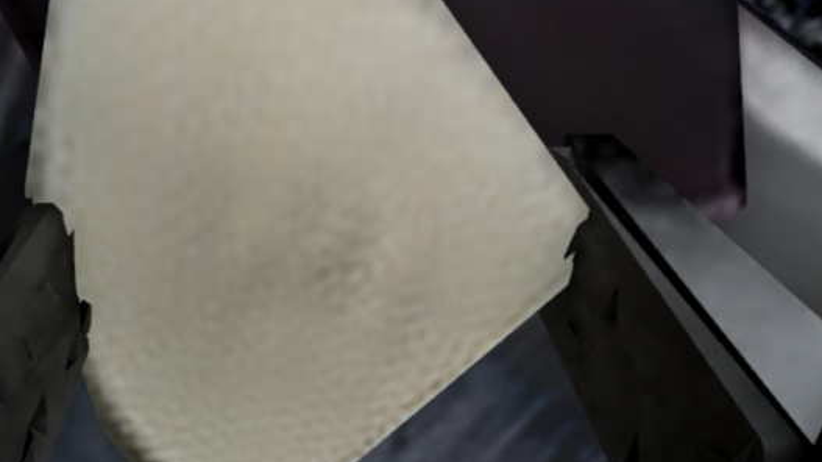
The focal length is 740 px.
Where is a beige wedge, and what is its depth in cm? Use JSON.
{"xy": [231, 341], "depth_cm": 6.7}
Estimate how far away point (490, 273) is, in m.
0.06
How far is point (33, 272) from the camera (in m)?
0.05
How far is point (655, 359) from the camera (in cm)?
4.7
